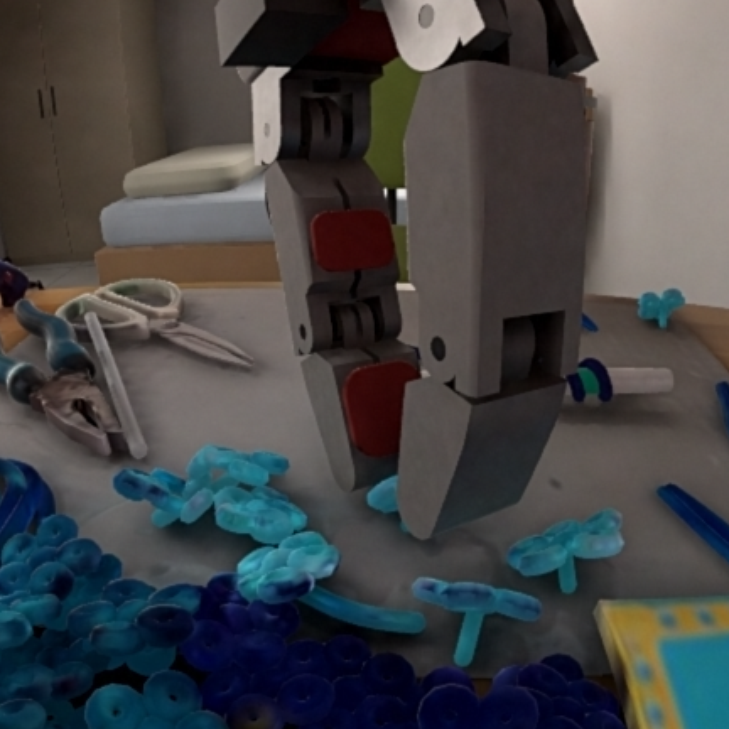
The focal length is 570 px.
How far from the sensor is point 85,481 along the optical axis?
20.4 cm

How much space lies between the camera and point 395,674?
0.412 ft

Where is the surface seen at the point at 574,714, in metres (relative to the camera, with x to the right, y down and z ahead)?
(0.052, 0.080, 0.110)

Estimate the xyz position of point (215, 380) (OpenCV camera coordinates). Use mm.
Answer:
(-75, 8, 279)

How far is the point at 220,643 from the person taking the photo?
125 millimetres

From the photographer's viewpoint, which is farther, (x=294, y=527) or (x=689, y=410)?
(x=689, y=410)

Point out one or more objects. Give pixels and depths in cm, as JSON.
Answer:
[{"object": "scissors", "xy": [112, 302], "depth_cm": 36.1}]

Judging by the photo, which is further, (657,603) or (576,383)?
(576,383)

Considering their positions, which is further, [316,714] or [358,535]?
[358,535]

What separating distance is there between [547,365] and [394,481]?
0.204 feet

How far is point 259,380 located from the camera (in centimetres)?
28.0

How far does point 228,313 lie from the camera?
36.1 cm

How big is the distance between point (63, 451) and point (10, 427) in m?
0.043

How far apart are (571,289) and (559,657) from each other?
0.311ft

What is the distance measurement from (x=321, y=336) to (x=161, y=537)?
89 mm

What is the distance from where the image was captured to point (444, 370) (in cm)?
13.2

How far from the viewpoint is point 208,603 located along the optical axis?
0.449ft

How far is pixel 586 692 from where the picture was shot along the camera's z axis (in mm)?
121
